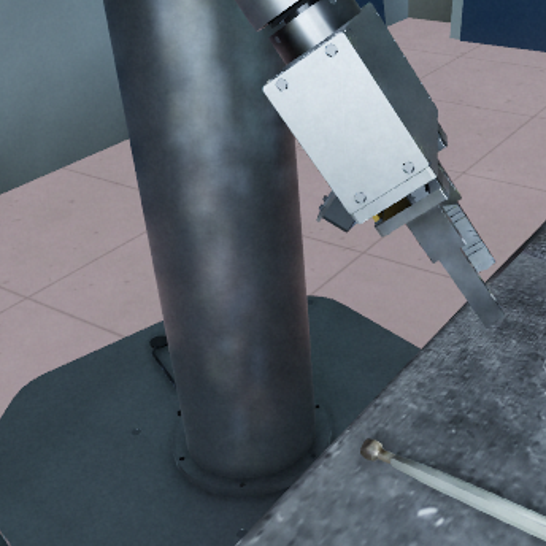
**camera to the glass cutter near column 426, row 473 distance pls
In centimeters, please. Return JSON.**
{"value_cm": 44.0}

**delta depth the surface at column 207, row 29 vs the surface at column 419, row 473? In centimeters, please. Return JSON.**
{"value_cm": 23.1}

**Could you estimate how far the surface at column 480, row 257 is from the camera? In centimeters, please. Return JSON.**
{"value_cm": 46.2}

**What is the direct line distance between the glass cutter near column 426, row 473 and the surface at column 207, row 29? In centimeters, please. Return JSON.**
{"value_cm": 41.4}

**Distance from the surface at column 156, row 61 to the surface at column 88, row 432? In centimeters, please. Return JSON.**
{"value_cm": 53.3}

**the depth at the surface at column 267, row 476? In centimeters, please. Return JSON.**
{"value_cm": 92.4}

**Could you estimate how far the surface at column 434, row 186 is from the camera? In centimeters, please. Return JSON.**
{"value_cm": 35.9}

**Assess if the surface at column 156, row 61 is at a larger distance from the camera than the surface at column 88, row 432. Return JSON.**
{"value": false}

